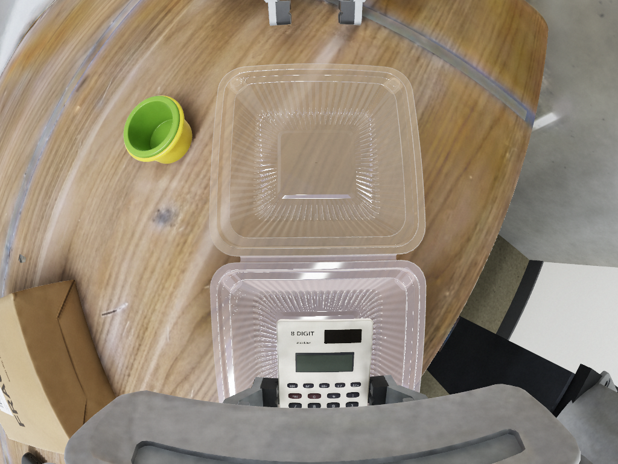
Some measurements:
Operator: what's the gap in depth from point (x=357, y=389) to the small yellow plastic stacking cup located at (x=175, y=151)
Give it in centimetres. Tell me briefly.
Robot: Estimated 5.1 cm.
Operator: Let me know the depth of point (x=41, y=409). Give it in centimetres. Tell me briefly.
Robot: Roughly 13.1 cm from the viewpoint.
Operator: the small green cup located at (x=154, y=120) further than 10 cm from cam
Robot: yes
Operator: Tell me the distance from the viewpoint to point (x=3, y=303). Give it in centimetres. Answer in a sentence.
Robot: I'd estimate 13.2 cm.
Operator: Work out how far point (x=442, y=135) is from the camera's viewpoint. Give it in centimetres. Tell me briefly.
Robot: Close to 22.5 cm.
